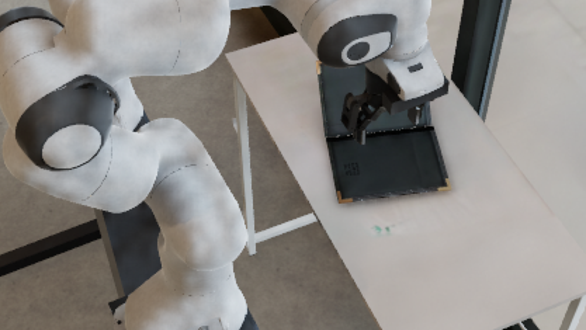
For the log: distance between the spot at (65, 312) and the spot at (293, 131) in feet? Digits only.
3.1
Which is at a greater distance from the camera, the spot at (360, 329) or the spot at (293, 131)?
spot at (360, 329)
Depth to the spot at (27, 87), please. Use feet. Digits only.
3.4
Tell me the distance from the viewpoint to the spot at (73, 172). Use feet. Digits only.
3.8
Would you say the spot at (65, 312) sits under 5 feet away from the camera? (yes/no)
no
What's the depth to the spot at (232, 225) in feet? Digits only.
4.3
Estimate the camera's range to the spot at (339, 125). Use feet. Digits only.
6.3
